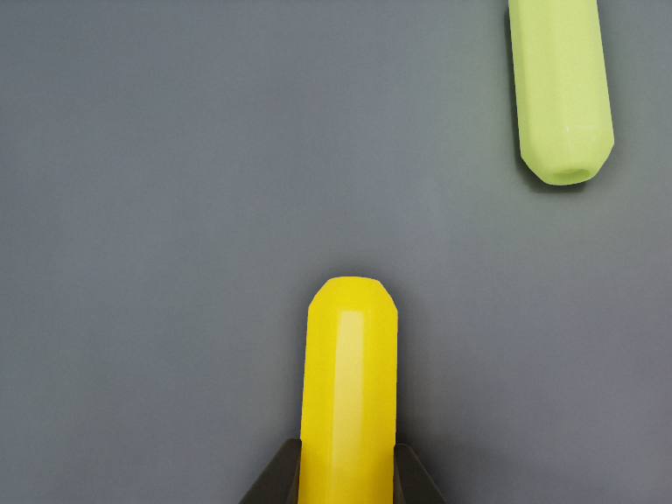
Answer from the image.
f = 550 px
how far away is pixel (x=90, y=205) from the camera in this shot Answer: Pixel (x=90, y=205) sits about 5.1 inches away.
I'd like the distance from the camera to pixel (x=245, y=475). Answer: Looks like 4.5 inches.
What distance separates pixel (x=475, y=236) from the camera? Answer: Estimated at 5.0 inches.
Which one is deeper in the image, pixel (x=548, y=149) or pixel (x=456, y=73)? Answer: Pixel (x=456, y=73) is more distant.
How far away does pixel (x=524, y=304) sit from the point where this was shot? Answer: Roughly 4.8 inches.
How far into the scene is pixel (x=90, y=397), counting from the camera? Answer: The camera is 4.6 inches from pixel (x=90, y=397).
